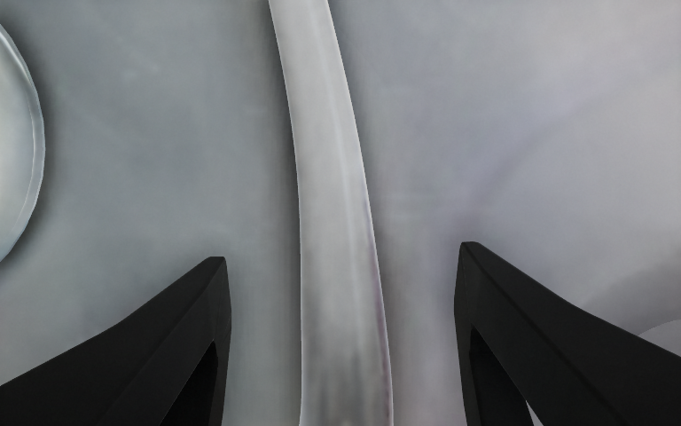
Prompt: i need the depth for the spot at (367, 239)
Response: 120 mm

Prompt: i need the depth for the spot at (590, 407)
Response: 61 mm

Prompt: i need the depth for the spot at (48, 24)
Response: 132 mm

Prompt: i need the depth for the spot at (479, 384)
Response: 104 mm

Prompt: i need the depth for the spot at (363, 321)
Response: 119 mm

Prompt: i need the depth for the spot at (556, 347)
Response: 70 mm

